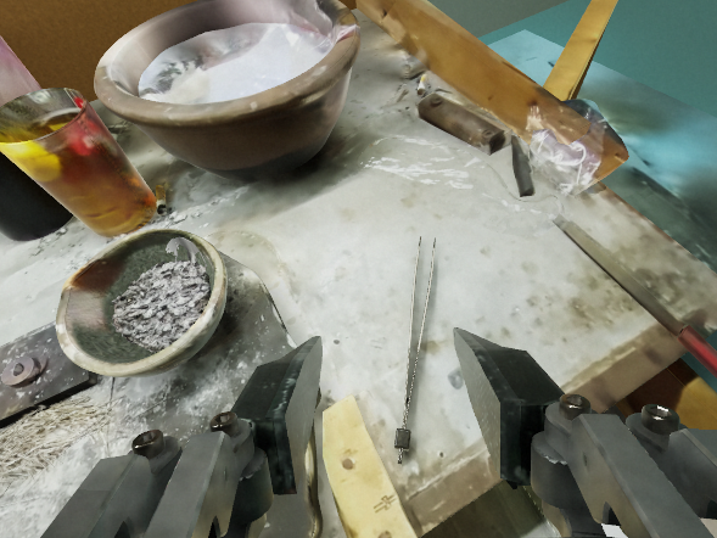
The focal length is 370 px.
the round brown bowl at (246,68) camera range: 0.358 meters
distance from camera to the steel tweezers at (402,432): 0.223 meters
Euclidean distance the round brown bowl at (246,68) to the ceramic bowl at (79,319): 0.269 meters
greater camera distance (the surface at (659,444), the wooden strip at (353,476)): the wooden strip at (353,476)
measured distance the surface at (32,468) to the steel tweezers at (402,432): 0.212 meters
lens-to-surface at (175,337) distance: 0.228 meters
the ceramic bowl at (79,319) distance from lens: 0.222 meters
